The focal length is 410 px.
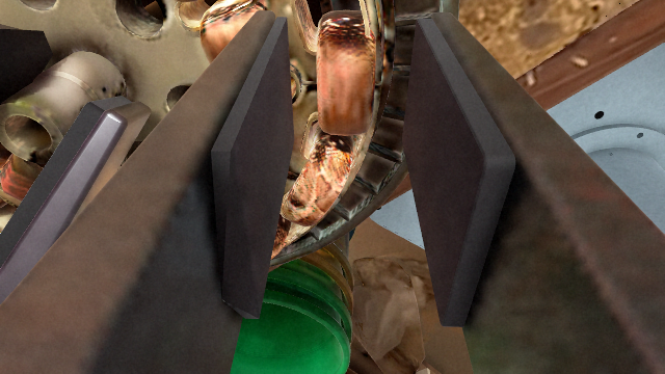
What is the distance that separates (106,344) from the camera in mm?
24

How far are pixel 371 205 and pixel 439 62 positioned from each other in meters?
0.085

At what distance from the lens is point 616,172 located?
56.2 cm

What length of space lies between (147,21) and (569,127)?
62.9cm

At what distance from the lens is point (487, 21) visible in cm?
15.2

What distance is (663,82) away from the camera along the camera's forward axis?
0.550m

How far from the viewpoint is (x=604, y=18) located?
0.150m

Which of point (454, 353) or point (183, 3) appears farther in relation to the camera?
point (454, 353)

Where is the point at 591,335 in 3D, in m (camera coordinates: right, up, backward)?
(0.018, -0.010, -0.028)

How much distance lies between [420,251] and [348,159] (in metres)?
1.179

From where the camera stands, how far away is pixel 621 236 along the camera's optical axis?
3.1 cm

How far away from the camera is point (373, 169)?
14.1cm

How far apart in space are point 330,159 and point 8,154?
100mm

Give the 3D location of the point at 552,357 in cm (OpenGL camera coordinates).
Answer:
(1.8, -1.4, -3.3)

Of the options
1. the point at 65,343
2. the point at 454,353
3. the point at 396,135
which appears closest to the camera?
the point at 65,343

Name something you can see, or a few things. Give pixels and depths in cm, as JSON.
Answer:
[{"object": "copper winding", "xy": [338, 55], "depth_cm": 8.9}]

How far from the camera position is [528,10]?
0.149 meters

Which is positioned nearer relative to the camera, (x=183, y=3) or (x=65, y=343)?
(x=65, y=343)
